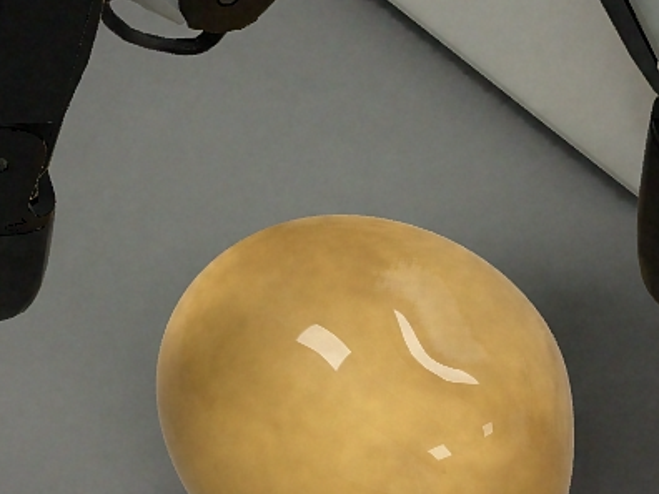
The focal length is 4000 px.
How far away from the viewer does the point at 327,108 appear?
0.80 meters

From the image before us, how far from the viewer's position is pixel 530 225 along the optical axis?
766 mm

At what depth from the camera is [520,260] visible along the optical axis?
759 millimetres

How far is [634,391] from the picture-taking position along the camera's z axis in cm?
72.7

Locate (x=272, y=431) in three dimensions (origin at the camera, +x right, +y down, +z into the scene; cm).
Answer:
(-0.9, 3.0, 65.4)

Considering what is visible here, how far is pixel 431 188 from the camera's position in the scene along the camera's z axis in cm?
77.8

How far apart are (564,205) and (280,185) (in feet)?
0.19

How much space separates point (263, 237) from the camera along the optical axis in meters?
0.68

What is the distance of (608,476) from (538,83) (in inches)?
3.73

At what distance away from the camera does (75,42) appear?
61.7 cm

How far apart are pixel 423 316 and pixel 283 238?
34 millimetres

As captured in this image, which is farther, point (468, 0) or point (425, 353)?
point (468, 0)

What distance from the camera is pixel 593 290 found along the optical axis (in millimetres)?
750

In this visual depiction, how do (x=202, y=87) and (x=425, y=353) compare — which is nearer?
(x=425, y=353)

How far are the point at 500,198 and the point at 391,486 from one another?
13.7 centimetres

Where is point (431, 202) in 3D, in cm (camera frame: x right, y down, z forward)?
(2.0, -0.9, 77.4)

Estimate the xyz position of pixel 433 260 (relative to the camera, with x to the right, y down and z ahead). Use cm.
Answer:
(1.7, 0.2, 66.8)

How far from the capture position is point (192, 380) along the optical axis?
2.192 feet

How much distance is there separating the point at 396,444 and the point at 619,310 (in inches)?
4.31

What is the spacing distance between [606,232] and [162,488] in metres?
0.10
